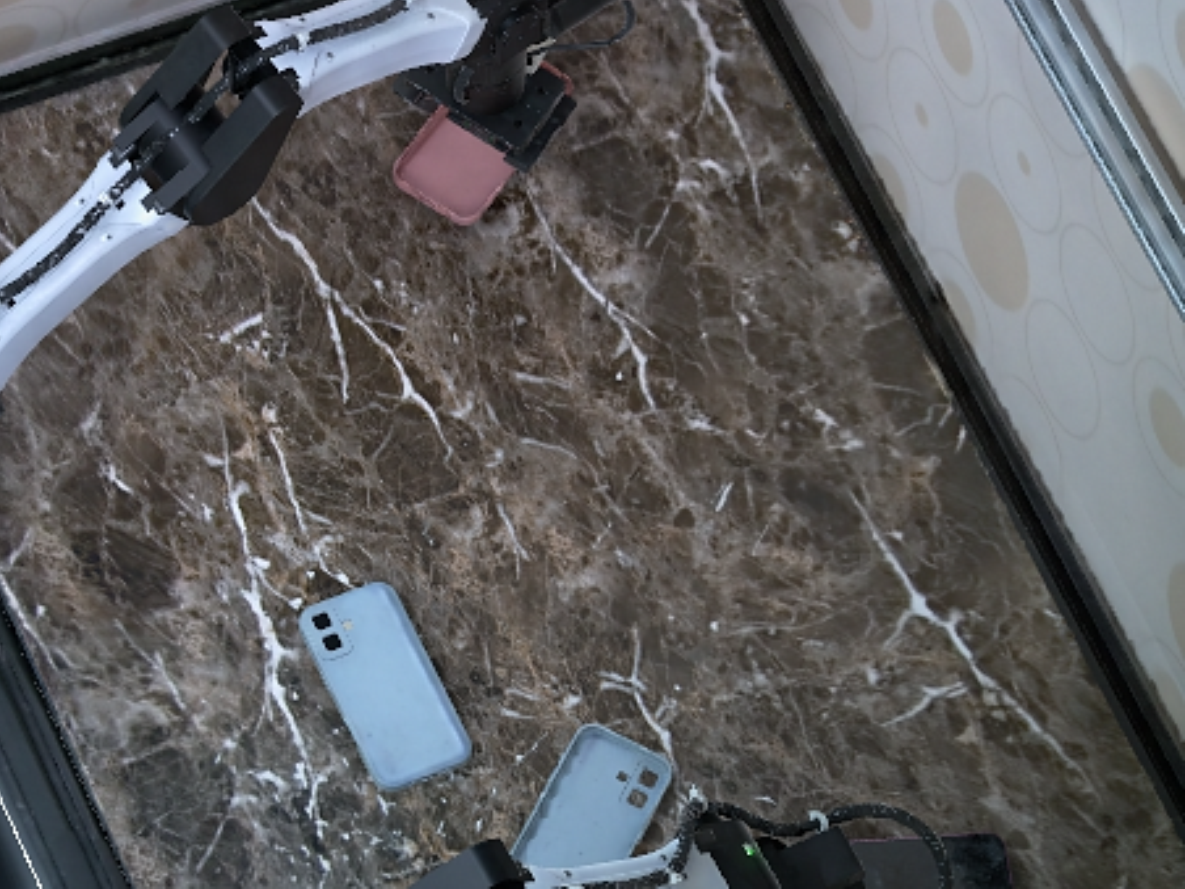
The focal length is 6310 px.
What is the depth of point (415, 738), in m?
4.407
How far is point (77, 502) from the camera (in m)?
4.478
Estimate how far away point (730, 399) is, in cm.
457.1
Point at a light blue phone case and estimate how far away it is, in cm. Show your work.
Pixel: (420, 714)
Edges: (339, 595), (431, 778)
Span in pixels = √((431 − 339)² + (778 − 595)²) = 205 px
Physical span ≈ 15.1 cm
Depth = focal length × physical span / span in pixels = 6310 × 15.1 / 205 = 464.8 cm
